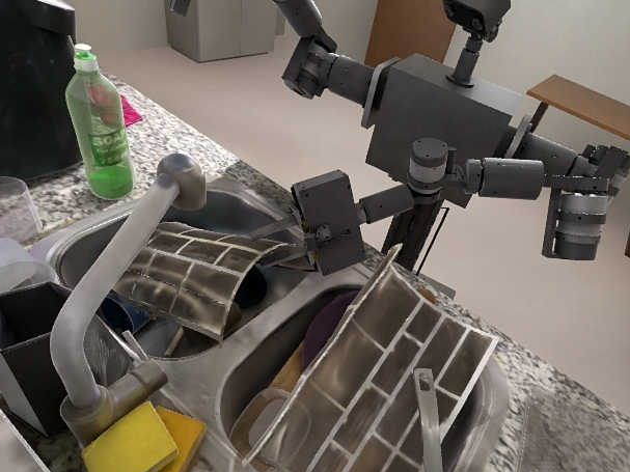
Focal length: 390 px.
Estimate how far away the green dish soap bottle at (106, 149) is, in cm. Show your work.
Physical size ~ 24.6 cm
Opposite edges: (85, 69), (119, 198)
Size in pixels = sqrt((119 - 85)**2 + (198 - 69)**2) = 133 px
Depth = focal length * physical size / size in pixels = 390 * 24.6 / 133 = 72.1 cm
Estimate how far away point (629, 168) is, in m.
0.855
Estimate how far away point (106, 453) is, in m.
0.438
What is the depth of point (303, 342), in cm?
72.0
